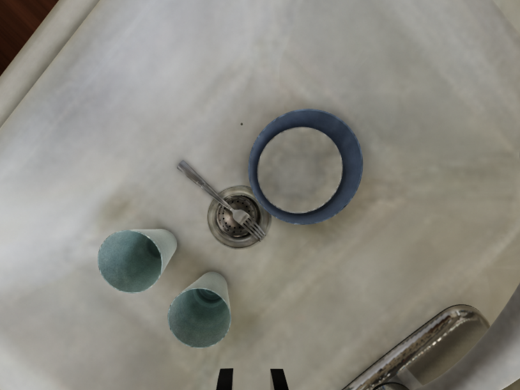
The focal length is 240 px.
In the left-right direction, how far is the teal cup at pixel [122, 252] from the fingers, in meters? 0.193 meters left.
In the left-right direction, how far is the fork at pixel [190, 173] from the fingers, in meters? 0.097 meters left.
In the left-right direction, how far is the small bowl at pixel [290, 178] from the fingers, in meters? 0.079 meters right.
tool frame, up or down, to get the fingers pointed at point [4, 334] Down.
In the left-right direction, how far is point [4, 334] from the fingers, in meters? 0.282 meters left.
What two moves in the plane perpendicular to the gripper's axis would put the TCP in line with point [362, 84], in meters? 0.151 meters right, then 0.266 meters up.
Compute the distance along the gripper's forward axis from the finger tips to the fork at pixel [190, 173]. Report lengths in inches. Approx. 11.9 inches.
